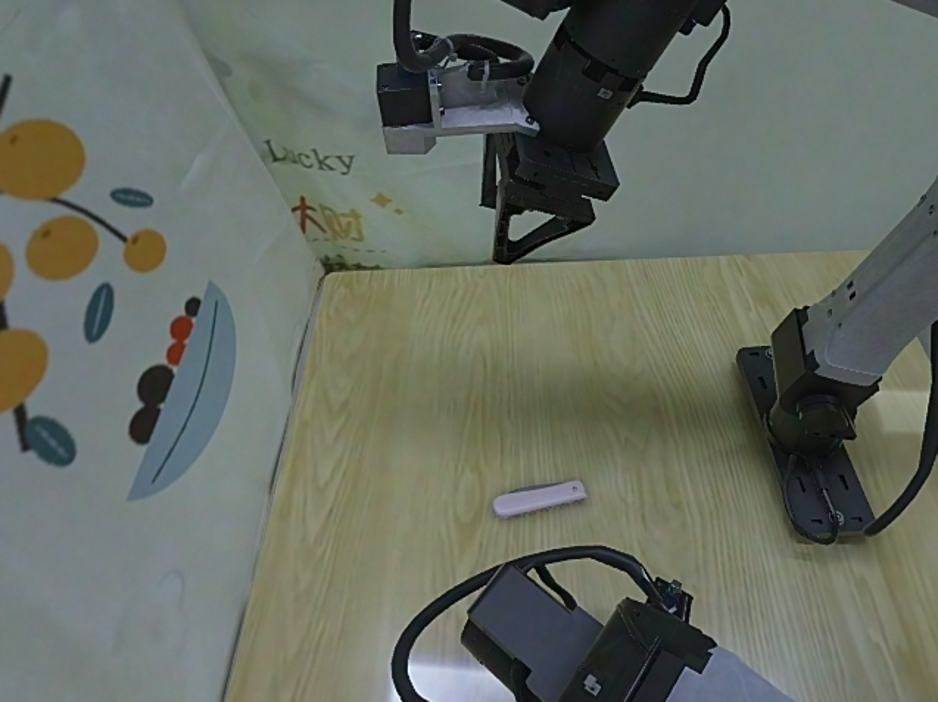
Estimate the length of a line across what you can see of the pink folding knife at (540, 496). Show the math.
Physical size: about 9.0 cm
Opposite edges: (493, 507), (583, 486)
Apparent size = sqrt((583 - 493)^2 + (507 - 486)^2) = 92 px
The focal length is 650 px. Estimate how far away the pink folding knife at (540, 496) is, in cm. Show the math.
Depth = focal length * physical size / apparent size = 650 * 9.0 / 92 = 63.6 cm
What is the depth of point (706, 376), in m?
0.713
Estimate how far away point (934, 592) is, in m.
0.562
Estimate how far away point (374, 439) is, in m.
0.688
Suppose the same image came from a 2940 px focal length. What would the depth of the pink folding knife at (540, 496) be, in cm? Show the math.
Depth = focal length * physical size / apparent size = 2940 * 9.0 / 92 = 287.6 cm
